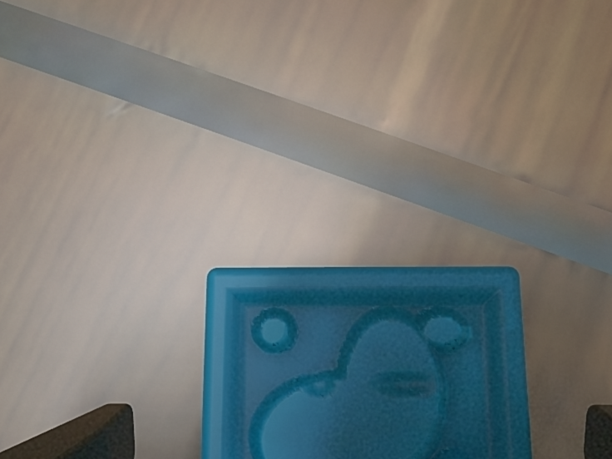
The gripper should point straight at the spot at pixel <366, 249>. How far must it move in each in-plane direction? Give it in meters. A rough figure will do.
right by 0.01 m, up by 0.02 m
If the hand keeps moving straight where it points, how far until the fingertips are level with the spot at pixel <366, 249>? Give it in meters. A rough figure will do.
around 0.06 m
